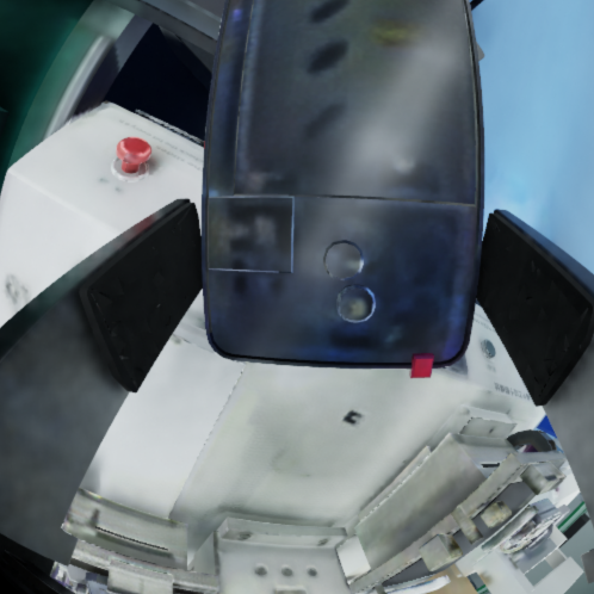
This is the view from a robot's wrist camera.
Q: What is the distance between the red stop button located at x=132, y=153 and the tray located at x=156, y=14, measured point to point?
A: Just about 9.1 cm.
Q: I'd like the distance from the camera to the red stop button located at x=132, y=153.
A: That's 14.5 cm.
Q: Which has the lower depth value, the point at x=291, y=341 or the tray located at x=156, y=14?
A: That's the point at x=291, y=341.
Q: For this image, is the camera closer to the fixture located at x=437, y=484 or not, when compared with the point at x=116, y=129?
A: no
